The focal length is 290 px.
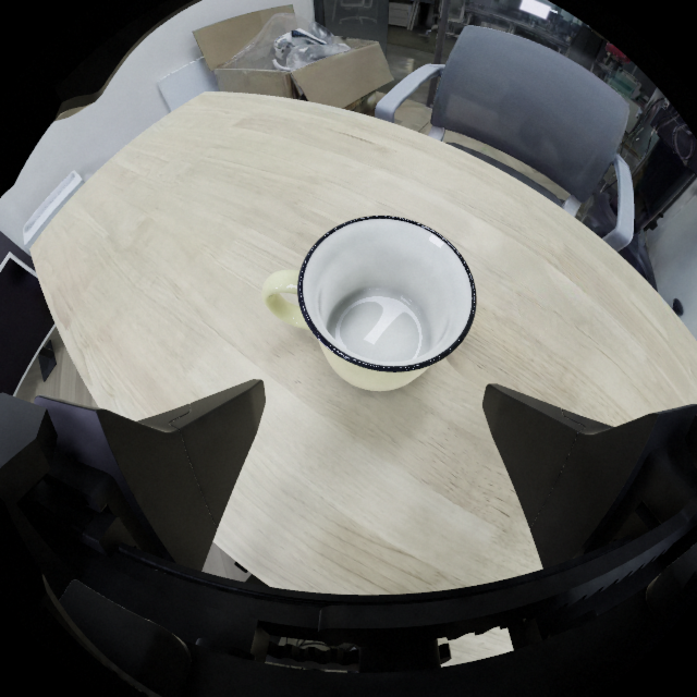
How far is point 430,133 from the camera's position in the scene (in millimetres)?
688

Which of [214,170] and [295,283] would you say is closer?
[295,283]

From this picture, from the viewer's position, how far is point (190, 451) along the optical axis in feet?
0.203

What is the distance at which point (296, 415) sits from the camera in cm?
21.3

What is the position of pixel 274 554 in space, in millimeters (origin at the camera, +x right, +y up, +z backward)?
(-55, -154, -178)

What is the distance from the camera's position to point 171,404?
0.707 ft

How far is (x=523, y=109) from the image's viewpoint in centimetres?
47.0

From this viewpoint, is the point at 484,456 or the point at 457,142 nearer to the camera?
the point at 484,456

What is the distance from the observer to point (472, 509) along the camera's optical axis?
7.32 inches

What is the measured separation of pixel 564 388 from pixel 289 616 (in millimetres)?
272

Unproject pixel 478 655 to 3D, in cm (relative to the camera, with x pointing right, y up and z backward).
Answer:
(11.3, -26.6, -13.6)

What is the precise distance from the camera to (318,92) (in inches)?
37.09

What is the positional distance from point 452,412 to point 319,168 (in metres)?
0.298

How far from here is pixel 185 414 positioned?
0.068 metres

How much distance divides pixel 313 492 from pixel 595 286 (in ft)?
1.164

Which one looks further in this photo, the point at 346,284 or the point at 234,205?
the point at 234,205

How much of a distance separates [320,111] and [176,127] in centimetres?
28.0
